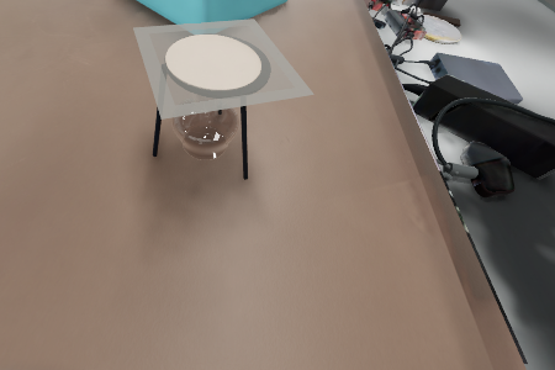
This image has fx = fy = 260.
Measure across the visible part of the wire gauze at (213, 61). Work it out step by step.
Physical size ≈ 12.5 cm
Endpoints: (146, 73), (281, 51)
Size in pixels = √((281 − 146)² + (73 − 51)²) = 137 px
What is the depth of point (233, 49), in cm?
23.7
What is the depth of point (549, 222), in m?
0.35
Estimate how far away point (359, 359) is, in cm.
21.4
